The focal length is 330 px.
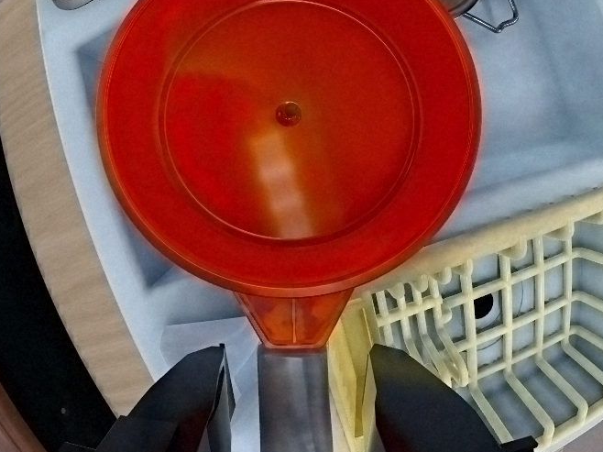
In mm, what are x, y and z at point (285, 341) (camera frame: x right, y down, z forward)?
(-4, 28, 77)

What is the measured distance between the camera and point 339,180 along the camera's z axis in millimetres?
98

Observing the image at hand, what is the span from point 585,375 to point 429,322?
0.412 feet

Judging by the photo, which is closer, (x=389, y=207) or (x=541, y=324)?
(x=389, y=207)

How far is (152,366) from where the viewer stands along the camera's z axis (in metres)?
0.108

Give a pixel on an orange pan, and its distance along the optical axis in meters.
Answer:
[304, 111], 0.094 meters

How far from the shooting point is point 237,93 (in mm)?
93

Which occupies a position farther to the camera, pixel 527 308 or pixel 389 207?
pixel 527 308

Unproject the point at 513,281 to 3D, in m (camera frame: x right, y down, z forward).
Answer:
(0.115, 0.027, 0.154)

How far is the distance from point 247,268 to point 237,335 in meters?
0.026

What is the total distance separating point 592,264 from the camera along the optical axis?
0.147 metres

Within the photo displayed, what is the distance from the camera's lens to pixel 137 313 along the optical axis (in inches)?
4.11

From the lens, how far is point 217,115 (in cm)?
9.4

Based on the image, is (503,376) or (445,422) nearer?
(445,422)

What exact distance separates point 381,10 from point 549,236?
0.103 metres

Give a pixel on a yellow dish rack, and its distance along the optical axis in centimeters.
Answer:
(349,439), 10.8 centimeters

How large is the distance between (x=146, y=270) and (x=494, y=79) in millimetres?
189

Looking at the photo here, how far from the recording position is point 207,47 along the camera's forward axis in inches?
3.55

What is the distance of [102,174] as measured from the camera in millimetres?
98
